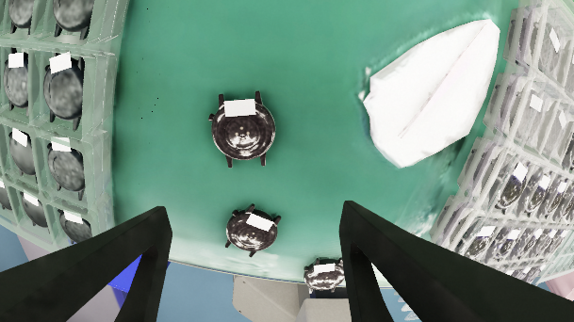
**how far should the hand go to the side and up or down to be in front of the white cloth near (401, 93)
A rough figure will do.**
10 centimeters to the right and 2 centimeters up

**Is the spot at (306, 205) found on the right side of the jaws from the camera's view? Write 1 for yes and 0 for no.**
1

**You're trying to reach the spot at (332, 127). Move left or right?**
Right

**How do I reposition the tool tip sideways and up or down so it's aimed at the spot at (270, 54)? A rough figure will do.**
1 centimeter to the right and 5 centimeters up

**What's the along-axis gap between the gripper tips and the spot at (332, 127)? A rough figure will do.**
11 centimeters

**How far is the white cloth near (401, 93) in front of your fingers, counting only the direction they point? A rough figure will do.**
10 centimeters

**From the fingertips, how far forward (along the gripper axis) is the spot at (270, 54)? A rough figure will do.**
11 centimeters

